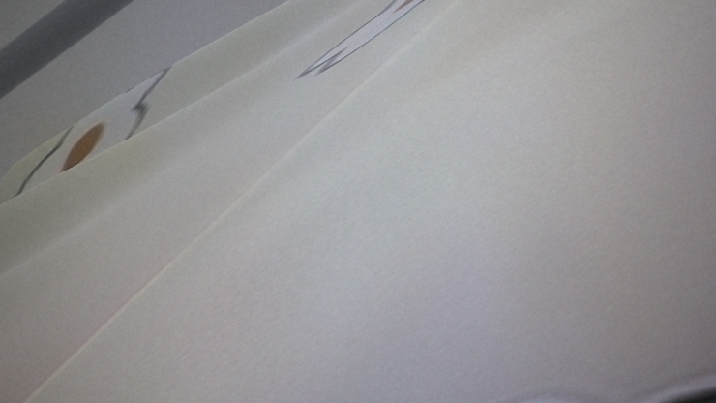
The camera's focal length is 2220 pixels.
Prompt: does the spot at pixel (248, 10) sit closer to the lens than the spot at pixel (81, 218) does
Write 1 for yes and 0 for no.
Response: 0

Prompt: does the spot at pixel (56, 151) sit closer to the lens than the spot at pixel (164, 207) does
Write 1 for yes and 0 for no.
Response: 0

Prompt: Is the spot at pixel (416, 235) out past 30 inches from the camera? Write 1 for yes and 0 for no.
Response: 0

Prompt: Guess how far the spot at pixel (451, 263) is from the lens. Answer in a sentence.
Response: The camera is 12.1 inches from the spot at pixel (451, 263).

Prompt: What's the camera's distance to the spot at pixel (455, 306)? Answer in a sentence.
Response: It's 11.4 inches away.

Prompt: The spot at pixel (248, 10) to the spot at pixel (56, 151), how far? Tell me briefly.
Response: About 28.2 inches apart.

